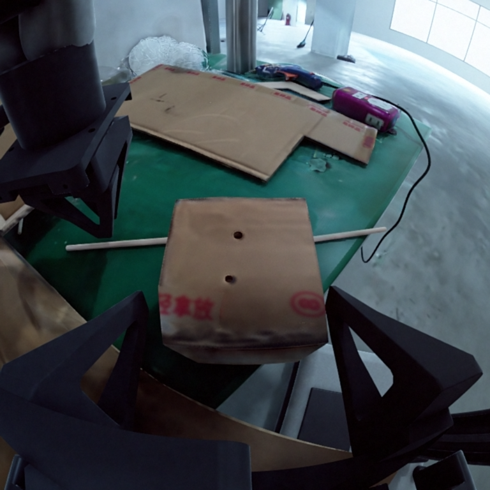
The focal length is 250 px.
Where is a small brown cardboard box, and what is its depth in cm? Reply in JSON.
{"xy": [210, 301], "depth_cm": 10.1}
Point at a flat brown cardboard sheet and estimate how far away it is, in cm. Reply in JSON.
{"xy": [164, 99], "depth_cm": 32.8}
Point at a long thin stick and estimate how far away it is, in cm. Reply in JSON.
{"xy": [332, 236], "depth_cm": 20.4}
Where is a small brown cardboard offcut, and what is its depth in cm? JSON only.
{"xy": [294, 87], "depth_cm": 38.7}
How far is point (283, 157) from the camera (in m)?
0.259
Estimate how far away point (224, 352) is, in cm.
10.0
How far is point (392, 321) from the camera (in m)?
0.073
